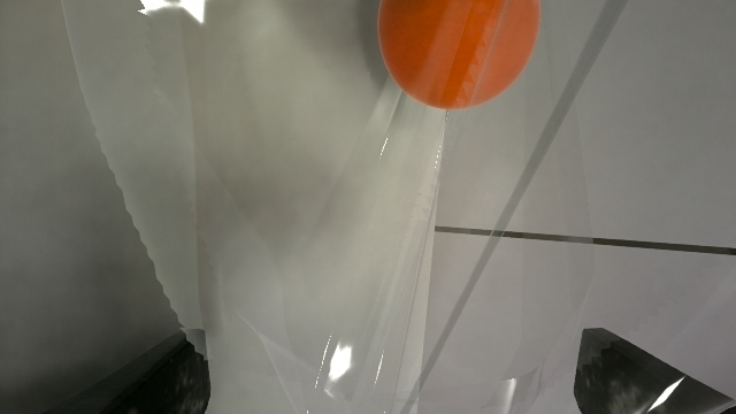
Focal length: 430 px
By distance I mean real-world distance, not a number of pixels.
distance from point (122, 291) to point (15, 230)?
Roughly 0.029 m.

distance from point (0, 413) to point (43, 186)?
Roughly 0.046 m.

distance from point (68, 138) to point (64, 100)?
Roughly 0.008 m.

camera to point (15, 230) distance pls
Approximately 0.085 m.

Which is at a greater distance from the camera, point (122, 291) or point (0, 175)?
Point (122, 291), by depth.

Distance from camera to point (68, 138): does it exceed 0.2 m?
no

